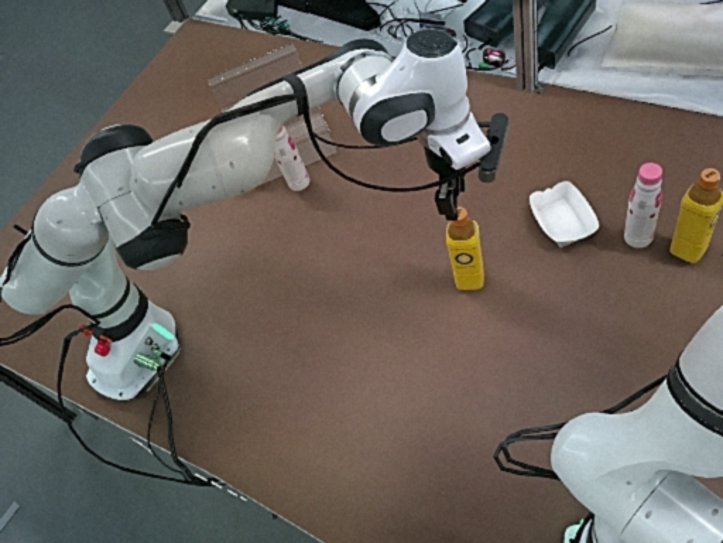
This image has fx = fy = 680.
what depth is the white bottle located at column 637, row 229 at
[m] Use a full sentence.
The photo places the white bottle located at column 637, row 229 at a depth of 1.34 m.
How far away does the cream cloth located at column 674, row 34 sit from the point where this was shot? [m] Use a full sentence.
The cream cloth located at column 674, row 34 lies at roughly 1.67 m from the camera.
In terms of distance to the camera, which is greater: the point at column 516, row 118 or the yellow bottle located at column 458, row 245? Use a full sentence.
From the camera's viewpoint, the farther of the point at column 516, row 118 and the yellow bottle located at column 458, row 245 is the point at column 516, row 118.
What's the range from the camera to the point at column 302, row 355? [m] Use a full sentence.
The distance between the lens and the point at column 302, row 355 is 1.43 m.
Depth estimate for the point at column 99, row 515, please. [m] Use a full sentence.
From where the picture was taken, the point at column 99, row 515 is about 2.11 m away.
